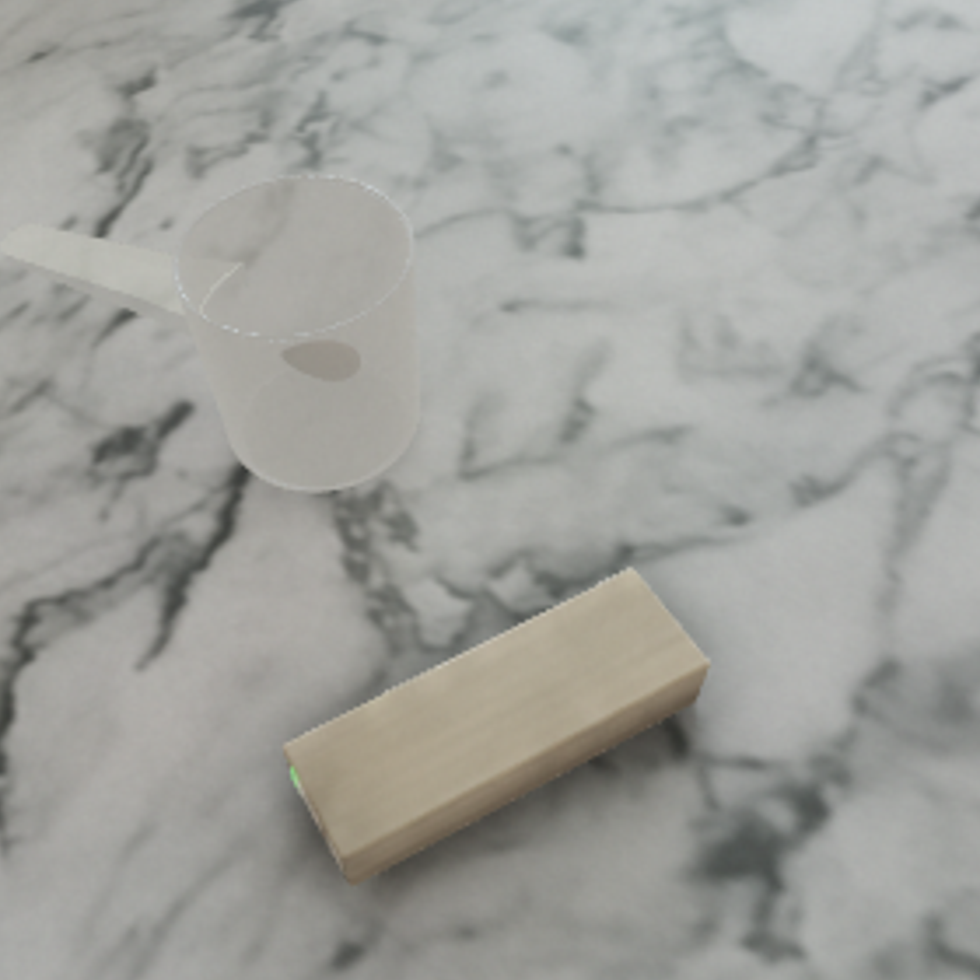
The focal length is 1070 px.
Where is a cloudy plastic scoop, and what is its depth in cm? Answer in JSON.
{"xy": [278, 285], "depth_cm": 24.0}
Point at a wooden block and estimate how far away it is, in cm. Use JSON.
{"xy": [635, 677], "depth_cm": 19.1}
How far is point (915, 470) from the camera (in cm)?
22.7
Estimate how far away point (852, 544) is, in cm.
21.9
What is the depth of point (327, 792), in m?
0.185
